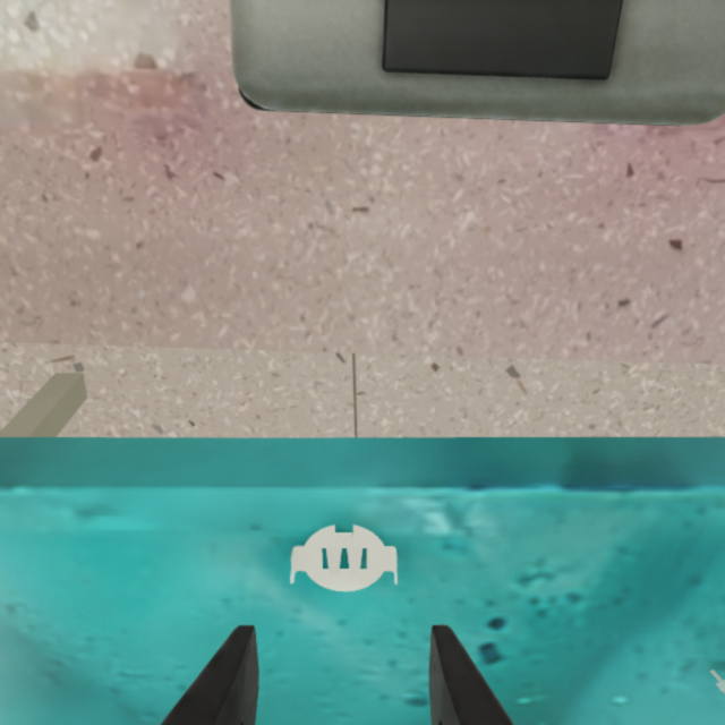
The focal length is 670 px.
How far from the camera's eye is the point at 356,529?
0.448 ft

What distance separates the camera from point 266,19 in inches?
22.47

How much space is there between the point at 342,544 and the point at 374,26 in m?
0.542

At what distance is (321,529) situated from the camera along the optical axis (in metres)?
0.137

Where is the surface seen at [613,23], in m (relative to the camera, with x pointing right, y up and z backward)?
(0.212, 0.286, -0.565)

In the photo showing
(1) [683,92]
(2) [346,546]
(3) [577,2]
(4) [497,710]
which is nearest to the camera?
(4) [497,710]

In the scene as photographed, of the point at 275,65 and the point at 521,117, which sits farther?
the point at 521,117

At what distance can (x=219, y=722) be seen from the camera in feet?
0.299

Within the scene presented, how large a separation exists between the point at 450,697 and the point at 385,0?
582 millimetres

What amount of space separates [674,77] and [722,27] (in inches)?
2.02

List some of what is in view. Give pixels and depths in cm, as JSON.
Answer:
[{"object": "metal disc", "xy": [320, 540], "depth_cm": 13.8}]

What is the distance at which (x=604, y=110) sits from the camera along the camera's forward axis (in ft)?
2.008

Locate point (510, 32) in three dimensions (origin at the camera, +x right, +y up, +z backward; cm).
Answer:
(12.5, 28.0, -56.8)

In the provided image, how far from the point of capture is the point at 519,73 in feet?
1.909

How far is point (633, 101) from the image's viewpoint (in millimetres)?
603

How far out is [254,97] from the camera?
613mm

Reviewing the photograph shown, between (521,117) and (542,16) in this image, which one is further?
(521,117)

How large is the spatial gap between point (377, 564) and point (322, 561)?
0.012 meters
